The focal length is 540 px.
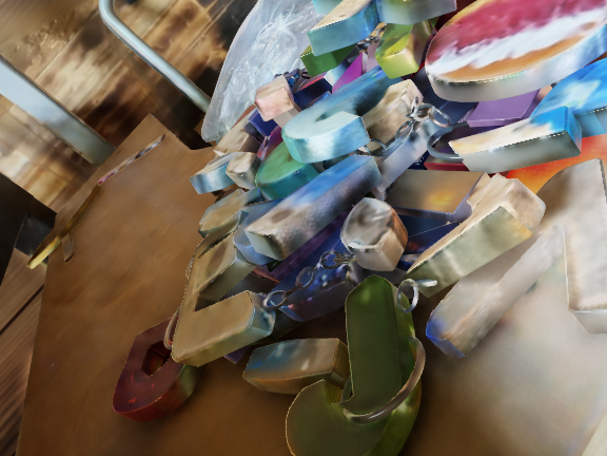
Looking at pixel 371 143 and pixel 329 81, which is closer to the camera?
pixel 371 143

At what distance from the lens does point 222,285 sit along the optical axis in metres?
0.17

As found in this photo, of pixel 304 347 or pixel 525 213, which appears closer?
pixel 525 213

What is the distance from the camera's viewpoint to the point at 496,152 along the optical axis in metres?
0.13

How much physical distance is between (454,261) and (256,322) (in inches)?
2.30

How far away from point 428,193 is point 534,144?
0.03 m

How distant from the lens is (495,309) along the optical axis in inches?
4.39

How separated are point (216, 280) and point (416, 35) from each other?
97 mm

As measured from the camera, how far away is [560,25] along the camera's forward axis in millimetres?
134

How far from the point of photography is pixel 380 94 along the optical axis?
0.17 metres

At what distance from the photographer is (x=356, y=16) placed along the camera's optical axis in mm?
159

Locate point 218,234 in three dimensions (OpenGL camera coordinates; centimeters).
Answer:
(-2.7, -0.2, -17.5)

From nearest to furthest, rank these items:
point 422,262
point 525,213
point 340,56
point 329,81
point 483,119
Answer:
point 525,213 → point 422,262 → point 483,119 → point 340,56 → point 329,81

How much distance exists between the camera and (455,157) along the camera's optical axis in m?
0.14

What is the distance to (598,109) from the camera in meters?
0.12

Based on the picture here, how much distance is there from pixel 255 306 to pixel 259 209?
1.41 inches

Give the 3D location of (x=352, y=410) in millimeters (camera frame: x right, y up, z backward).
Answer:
(10, -39, -114)

